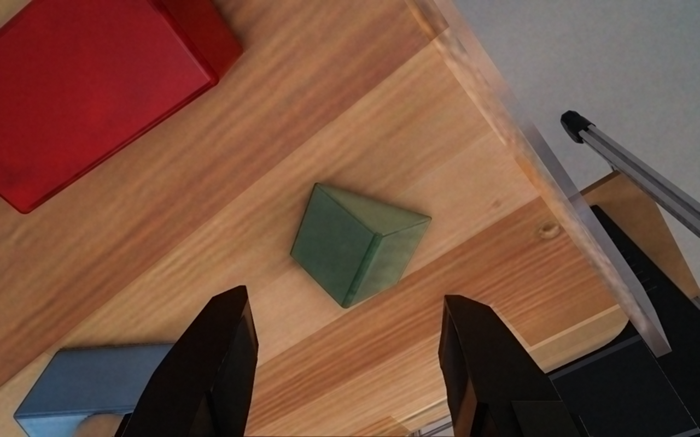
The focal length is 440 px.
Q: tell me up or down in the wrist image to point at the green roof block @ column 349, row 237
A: Up from the camera's view.
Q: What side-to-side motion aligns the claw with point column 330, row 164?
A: Best guess: 6 mm left.
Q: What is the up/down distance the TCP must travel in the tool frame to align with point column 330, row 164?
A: Jog 37 mm up.
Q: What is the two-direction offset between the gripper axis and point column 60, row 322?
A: It's 107 mm left and 26 mm down.
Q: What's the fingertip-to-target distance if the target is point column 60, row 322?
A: 113 mm from the fingertips.
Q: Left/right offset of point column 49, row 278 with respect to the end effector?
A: From here, 104 mm left.
